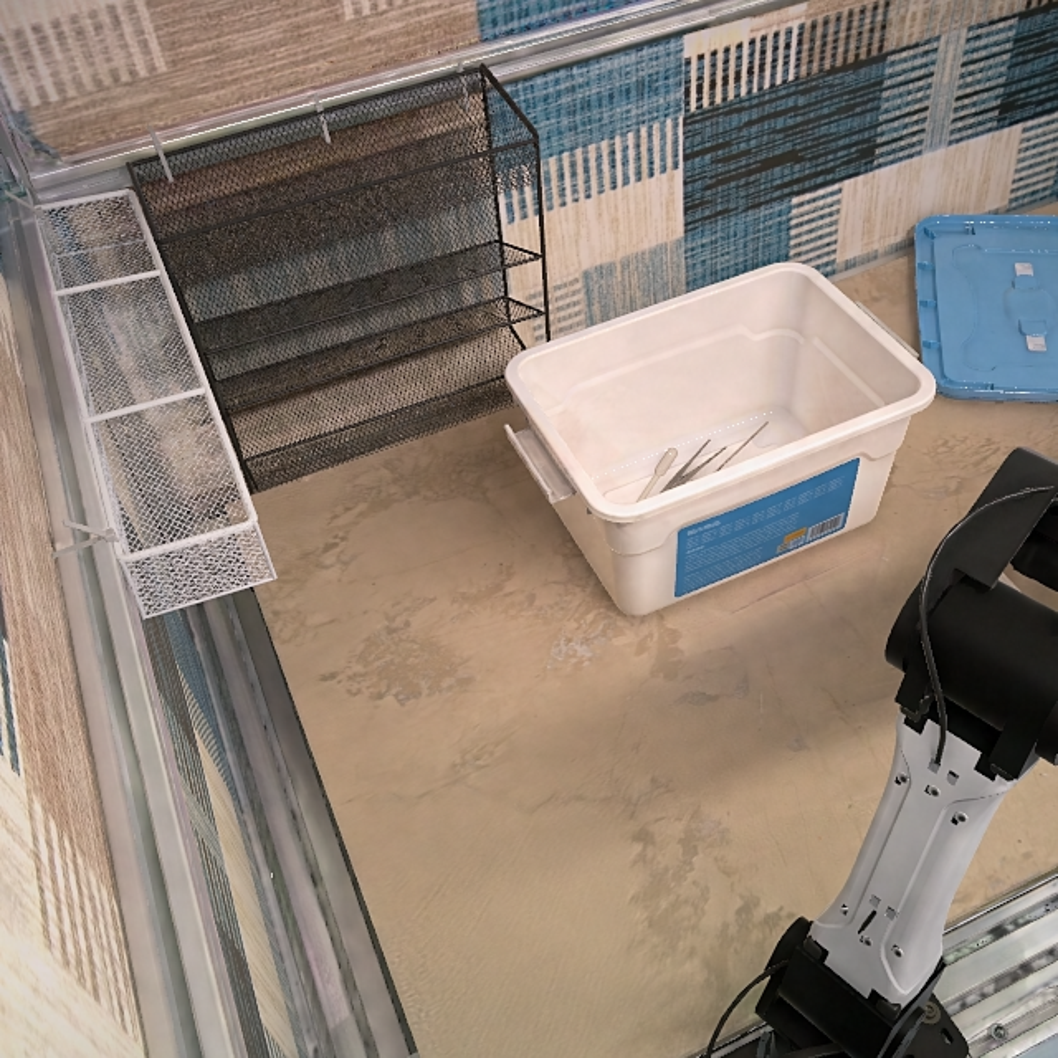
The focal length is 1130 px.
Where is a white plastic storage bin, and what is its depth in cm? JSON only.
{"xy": [769, 326], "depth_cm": 114.2}
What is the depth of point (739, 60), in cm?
116.7
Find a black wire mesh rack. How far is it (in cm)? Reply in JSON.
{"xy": [533, 142], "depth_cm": 92.9}
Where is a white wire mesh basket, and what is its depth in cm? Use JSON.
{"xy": [123, 552], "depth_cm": 62.9}
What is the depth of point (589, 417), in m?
1.122
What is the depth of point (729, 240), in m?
1.317
